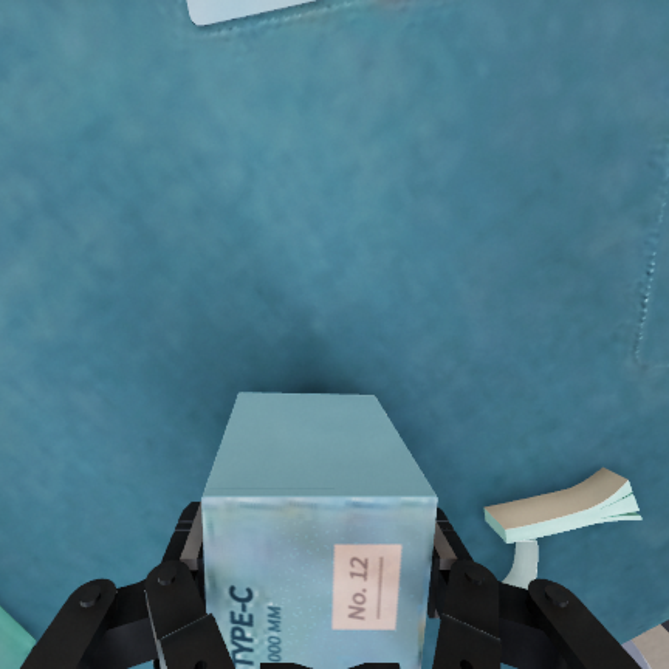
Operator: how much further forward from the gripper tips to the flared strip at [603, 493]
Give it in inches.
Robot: 2.3 inches in the pointing direction.
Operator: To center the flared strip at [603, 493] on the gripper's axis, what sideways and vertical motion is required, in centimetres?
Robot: It's 17.5 centimetres right and 3.5 centimetres down in the gripper's frame.
